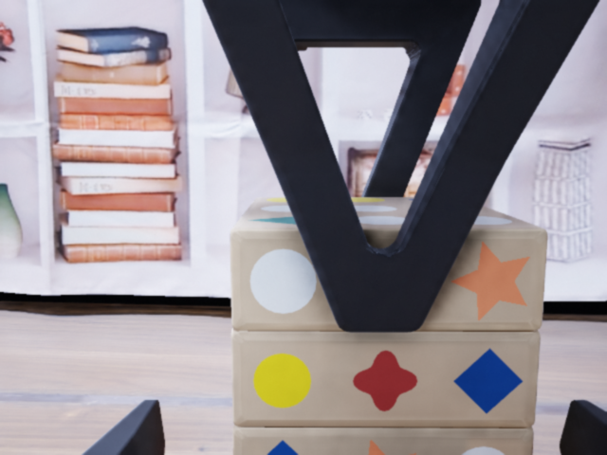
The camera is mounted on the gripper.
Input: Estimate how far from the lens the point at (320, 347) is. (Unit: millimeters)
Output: 103 millimetres
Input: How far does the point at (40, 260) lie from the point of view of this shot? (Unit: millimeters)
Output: 645 millimetres
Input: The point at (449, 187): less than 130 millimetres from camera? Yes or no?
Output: yes
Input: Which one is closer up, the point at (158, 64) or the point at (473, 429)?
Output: the point at (473, 429)
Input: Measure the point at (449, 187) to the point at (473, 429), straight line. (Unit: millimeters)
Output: 47 millimetres
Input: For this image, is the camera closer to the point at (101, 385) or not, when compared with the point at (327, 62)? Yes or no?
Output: yes
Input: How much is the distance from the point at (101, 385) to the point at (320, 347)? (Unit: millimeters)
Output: 428 millimetres
